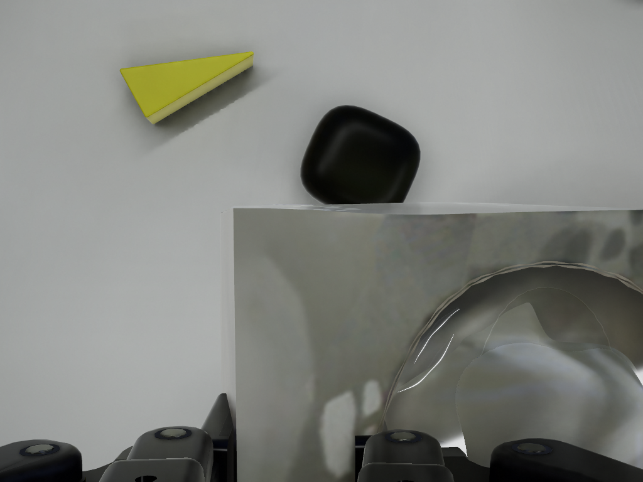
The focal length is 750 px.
- the depth at point 318,299? Report lengths in inches.
- Approximately 5.0 inches.
- Please tell me the depth of the yellow block near 174,92 as seen from the camera. Report lengths in inches.
- Approximately 13.9 inches.
- does point 170,9 sit further than 20 inches away from the lens
(Y/N)
- N.
- What's the depth to point 508,42? Report lengths in inches.
- Approximately 15.7 inches.
- How far is point 250,62 from where the picture was taken? Report lengths in inches.
- Approximately 14.6 inches.
